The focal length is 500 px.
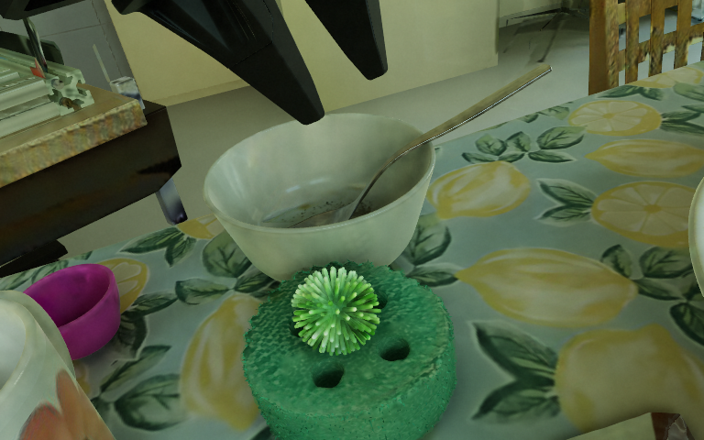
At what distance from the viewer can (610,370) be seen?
0.236 m

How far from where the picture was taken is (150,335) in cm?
29.6

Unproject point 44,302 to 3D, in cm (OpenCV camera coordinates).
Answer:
(-18.8, 5.0, 30.3)

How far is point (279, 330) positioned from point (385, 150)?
16.9 cm

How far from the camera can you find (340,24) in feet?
0.732

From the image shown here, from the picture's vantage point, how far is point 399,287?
25.0 cm

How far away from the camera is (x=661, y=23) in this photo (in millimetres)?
739

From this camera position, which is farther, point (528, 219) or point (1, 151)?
point (1, 151)

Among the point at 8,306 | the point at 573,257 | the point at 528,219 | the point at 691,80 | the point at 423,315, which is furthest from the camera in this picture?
the point at 691,80

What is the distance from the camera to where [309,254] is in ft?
0.875

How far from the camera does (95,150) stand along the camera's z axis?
53.5 cm

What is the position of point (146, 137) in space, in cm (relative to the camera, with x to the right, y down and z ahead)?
(-23.9, -9.5, 57.5)

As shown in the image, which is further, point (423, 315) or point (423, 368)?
point (423, 315)

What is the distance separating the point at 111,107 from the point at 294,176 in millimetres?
267

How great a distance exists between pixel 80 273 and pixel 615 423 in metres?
0.305

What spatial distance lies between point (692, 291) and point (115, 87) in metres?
0.568

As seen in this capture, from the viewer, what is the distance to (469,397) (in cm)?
23.4
